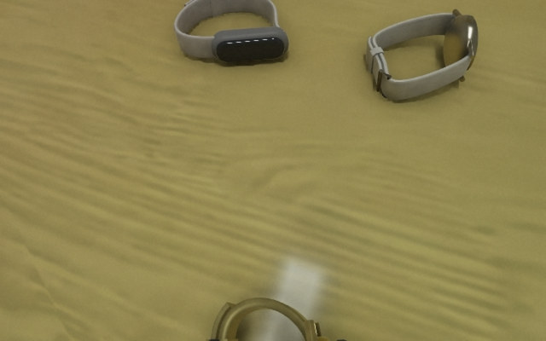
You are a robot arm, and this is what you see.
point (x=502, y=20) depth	227 mm
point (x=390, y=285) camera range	136 mm
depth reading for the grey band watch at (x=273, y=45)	195 mm
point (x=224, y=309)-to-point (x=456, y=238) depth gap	48 mm
